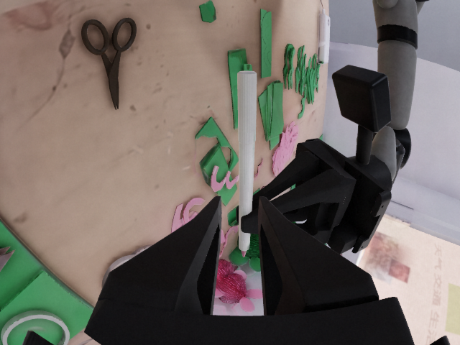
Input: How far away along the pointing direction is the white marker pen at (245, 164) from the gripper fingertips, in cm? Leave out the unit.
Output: 2.7
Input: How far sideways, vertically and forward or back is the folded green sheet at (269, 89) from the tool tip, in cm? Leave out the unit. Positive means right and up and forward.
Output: (5.5, 0.4, 31.7)
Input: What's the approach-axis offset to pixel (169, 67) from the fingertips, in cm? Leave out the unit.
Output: 14.6
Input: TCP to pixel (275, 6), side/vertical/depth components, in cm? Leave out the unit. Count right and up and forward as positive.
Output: (6.4, 16.4, 34.8)
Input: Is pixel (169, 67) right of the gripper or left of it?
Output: left
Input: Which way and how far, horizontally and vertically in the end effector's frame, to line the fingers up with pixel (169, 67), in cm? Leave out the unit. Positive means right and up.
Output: (-7.5, 5.9)
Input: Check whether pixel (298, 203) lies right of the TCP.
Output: yes
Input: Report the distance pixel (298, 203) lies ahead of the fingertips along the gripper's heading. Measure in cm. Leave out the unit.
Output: 2.9
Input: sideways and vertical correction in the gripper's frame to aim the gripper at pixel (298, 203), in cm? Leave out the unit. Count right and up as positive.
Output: (4.2, -2.2)
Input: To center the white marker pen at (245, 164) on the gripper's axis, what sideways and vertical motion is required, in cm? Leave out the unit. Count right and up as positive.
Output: (0.3, 1.0)
